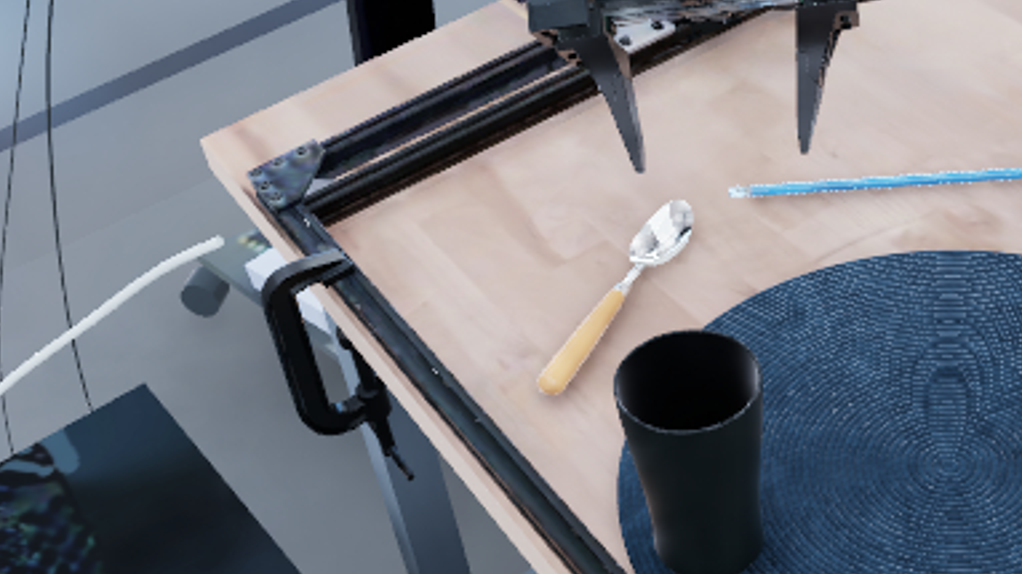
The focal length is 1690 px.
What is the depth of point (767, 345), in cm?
106.8
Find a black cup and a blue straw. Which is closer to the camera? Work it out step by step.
Black cup: pixel (689, 476), depth ~ 87.1 cm
Blue straw: pixel (759, 188), depth ~ 118.1 cm
Comparison: 87.1 < 118.1
Answer: black cup
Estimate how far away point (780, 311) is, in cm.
108.8
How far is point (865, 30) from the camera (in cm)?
131.0
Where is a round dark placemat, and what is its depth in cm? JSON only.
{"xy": [953, 529], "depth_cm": 92.9}
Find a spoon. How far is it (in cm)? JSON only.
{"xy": [676, 220], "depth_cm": 116.9}
